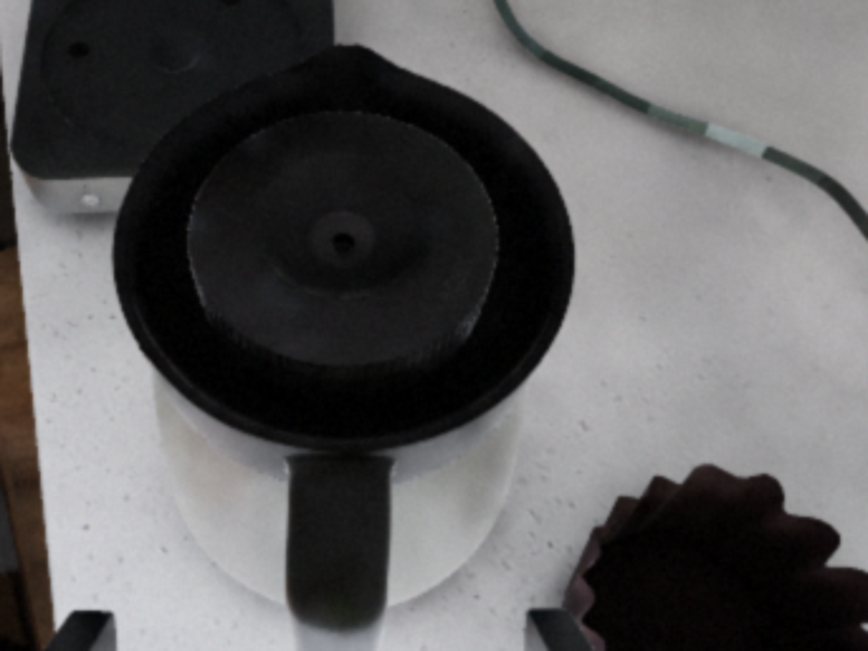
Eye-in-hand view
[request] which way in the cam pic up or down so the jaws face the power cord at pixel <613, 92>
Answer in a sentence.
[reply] In the camera picture, the vertical way to aim at the power cord is up.
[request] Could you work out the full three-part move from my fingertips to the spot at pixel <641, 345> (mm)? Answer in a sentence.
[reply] Relative to the gripper's fingertips, the spot at pixel <641, 345> is positioned 158 millimetres right, 13 millimetres up and 283 millimetres forward.
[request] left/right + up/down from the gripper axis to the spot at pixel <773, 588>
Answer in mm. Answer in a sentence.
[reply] The sideways and vertical offset from the gripper's axis to the spot at pixel <773, 588> is 188 millimetres right and 78 millimetres down.
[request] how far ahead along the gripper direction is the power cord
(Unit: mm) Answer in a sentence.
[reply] The forward offset of the power cord from the gripper's fingertips along the gripper's pointing direction is 379 millimetres.
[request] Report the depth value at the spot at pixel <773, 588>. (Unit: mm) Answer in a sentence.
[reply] Measured from the camera, the spot at pixel <773, 588> is 346 millimetres away.
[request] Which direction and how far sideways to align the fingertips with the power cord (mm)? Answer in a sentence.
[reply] For the fingers to line up with the power cord, the hand should shift 166 millimetres right.
